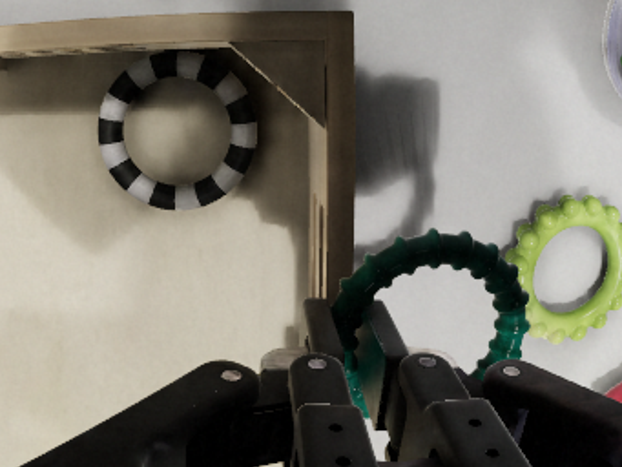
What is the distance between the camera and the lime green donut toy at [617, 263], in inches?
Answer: 10.0
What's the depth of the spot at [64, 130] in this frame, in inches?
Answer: 8.7
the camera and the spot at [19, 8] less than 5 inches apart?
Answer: No
